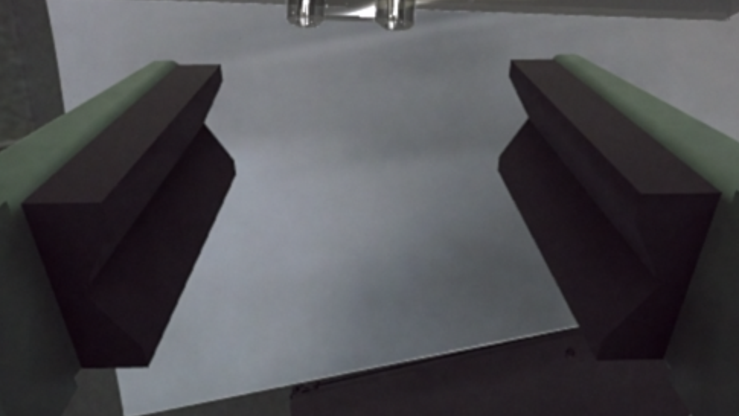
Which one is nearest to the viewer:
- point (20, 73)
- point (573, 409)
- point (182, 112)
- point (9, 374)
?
point (9, 374)

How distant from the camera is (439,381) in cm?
50.0

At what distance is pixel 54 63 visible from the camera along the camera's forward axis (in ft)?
2.868

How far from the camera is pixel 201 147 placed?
9.2 cm

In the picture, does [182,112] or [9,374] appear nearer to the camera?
[9,374]

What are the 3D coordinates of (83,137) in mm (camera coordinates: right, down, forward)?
(-33, -8, 62)

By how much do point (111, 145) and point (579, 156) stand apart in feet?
0.180

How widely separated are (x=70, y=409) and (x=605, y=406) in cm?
79.6

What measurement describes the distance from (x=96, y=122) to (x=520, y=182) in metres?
0.064

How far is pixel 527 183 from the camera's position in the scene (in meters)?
0.088

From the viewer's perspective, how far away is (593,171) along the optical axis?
6.0 centimetres

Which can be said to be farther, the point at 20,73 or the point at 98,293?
the point at 20,73

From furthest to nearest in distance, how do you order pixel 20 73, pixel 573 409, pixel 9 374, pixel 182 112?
1. pixel 20 73
2. pixel 573 409
3. pixel 182 112
4. pixel 9 374

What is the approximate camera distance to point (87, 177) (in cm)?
5.4

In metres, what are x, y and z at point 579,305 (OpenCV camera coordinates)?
(0.025, 0.012, 0.065)

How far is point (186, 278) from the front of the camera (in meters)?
0.073

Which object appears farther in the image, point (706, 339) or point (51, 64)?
point (51, 64)

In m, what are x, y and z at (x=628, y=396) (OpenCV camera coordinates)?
(0.240, 0.175, 0.502)

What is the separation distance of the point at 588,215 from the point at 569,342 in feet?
1.563

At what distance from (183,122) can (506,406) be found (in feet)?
1.620

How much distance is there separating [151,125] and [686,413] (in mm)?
577

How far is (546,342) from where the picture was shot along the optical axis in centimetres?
50.3

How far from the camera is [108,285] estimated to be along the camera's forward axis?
0.058 meters
